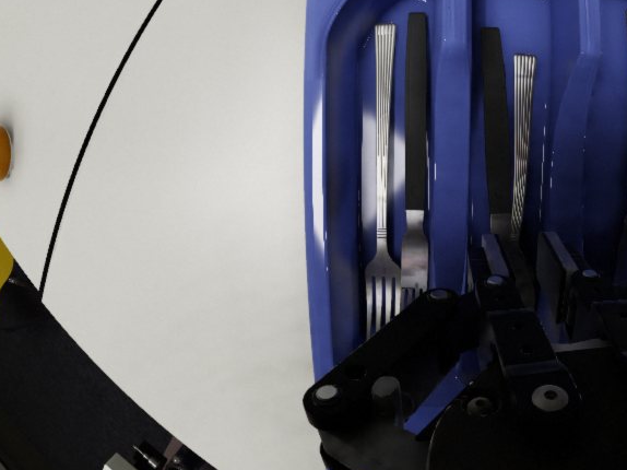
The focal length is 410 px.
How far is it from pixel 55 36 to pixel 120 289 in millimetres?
232

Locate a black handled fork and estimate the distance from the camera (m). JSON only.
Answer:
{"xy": [418, 121], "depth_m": 0.212}

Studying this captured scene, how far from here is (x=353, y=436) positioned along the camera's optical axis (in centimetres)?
8.0

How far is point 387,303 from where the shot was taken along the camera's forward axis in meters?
0.246

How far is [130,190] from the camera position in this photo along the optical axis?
0.295 m

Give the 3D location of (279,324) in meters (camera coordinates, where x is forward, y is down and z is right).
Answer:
(0.278, 0.061, -0.025)

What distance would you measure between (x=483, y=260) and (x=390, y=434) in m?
0.083

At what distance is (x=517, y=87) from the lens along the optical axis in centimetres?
19.6

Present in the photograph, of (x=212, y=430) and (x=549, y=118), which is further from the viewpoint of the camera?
(x=212, y=430)

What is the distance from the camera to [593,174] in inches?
7.63

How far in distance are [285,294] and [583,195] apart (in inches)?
7.83

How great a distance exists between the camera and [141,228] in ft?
0.978

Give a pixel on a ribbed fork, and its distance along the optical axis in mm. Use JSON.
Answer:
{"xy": [385, 68], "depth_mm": 216}

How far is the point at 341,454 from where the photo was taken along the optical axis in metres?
0.084

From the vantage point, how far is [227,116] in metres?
0.257

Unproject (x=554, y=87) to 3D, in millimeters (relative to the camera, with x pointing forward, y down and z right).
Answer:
(185, -82, 128)

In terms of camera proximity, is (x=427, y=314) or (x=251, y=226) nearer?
(x=427, y=314)

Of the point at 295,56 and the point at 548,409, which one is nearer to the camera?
the point at 548,409

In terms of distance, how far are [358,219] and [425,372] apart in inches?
5.77
